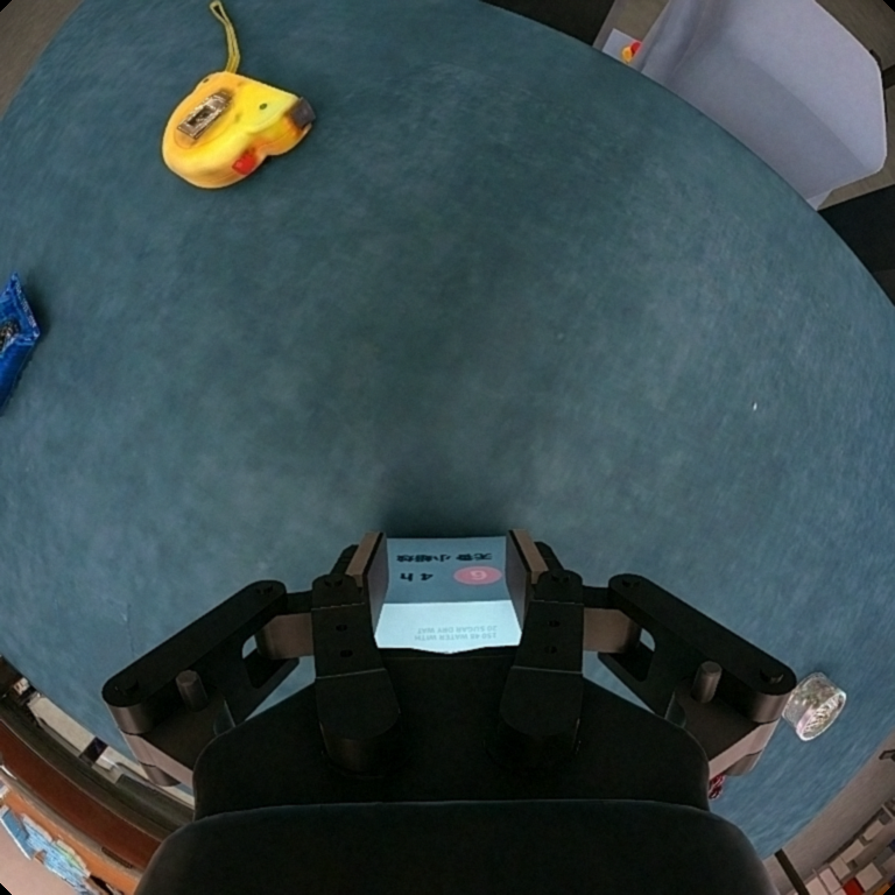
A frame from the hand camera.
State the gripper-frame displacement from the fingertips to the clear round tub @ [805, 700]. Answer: 0.326 m to the right / 0.203 m down / 0.057 m forward
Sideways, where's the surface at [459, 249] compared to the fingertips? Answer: 0.007 m to the right
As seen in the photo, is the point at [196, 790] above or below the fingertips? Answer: Below
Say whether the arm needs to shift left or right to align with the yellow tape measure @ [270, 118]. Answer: Left
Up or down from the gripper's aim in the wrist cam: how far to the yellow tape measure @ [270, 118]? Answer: 0.200 m up
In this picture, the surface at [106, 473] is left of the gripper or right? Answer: Left
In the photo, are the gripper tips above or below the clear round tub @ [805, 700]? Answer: Above
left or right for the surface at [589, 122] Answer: Right
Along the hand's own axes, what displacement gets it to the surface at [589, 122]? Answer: 0.083 m to the right / 0.218 m up / 0.080 m forward
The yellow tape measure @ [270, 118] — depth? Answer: Roughly 0.157 m
